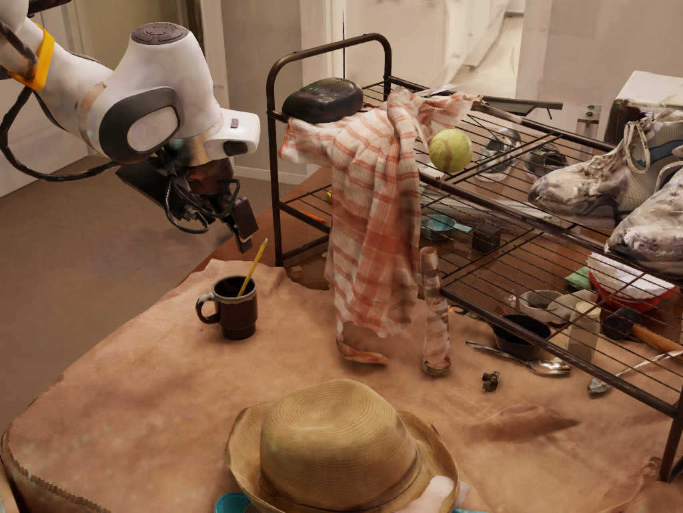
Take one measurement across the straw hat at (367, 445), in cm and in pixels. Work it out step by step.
Real span: about 29.0 cm
Opposite edges: (226, 445), (444, 445)
Apparent span = 444 - 226 = 218 px
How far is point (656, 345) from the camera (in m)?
1.271
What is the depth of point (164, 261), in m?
3.044
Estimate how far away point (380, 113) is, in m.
1.260
